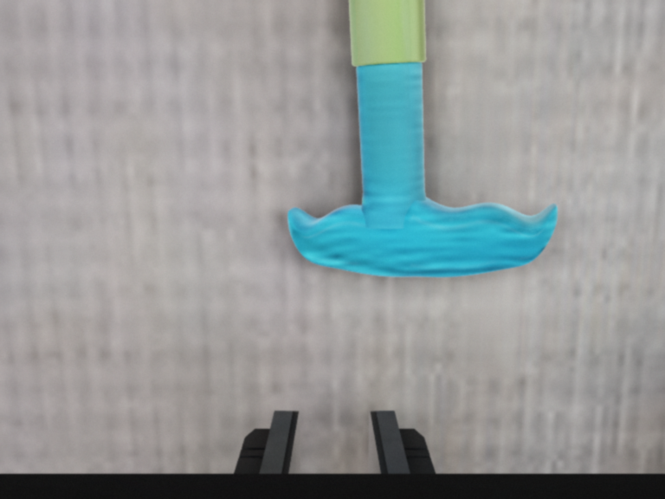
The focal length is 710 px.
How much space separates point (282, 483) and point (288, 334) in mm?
198

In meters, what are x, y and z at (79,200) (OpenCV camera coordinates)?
(-0.079, -0.015, 0.220)

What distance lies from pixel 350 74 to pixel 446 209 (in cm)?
5.0

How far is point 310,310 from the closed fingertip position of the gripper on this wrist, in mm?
53

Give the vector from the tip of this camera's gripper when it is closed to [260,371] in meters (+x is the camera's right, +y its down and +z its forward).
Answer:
(-0.024, -0.015, 0.043)

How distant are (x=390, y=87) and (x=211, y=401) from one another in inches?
4.67

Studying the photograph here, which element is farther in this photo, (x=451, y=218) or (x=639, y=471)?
(x=639, y=471)

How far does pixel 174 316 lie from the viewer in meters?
0.229

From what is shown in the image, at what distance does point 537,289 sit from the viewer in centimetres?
22.7

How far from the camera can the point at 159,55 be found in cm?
21.0

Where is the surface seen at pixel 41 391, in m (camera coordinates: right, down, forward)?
(-0.096, 0.047, 0.234)

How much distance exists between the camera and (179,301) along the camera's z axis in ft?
0.746

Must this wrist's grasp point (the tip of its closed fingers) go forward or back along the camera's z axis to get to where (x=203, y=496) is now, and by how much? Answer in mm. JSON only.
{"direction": "back", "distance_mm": 158}

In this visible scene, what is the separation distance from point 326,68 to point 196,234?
0.213ft

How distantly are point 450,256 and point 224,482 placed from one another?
0.551 feet

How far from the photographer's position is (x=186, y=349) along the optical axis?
23.1 centimetres

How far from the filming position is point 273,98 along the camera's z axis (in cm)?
21.3

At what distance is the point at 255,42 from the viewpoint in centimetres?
21.0

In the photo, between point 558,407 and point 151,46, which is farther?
point 558,407

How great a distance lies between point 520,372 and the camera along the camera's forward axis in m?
0.233

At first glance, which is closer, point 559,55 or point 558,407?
point 559,55

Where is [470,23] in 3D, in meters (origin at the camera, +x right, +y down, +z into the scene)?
(0.041, -0.066, 0.209)

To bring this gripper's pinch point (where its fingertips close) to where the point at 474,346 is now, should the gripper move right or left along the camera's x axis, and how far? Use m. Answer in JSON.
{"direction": "right", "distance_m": 0.046}

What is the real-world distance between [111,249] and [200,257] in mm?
28

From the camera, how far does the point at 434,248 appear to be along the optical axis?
196mm
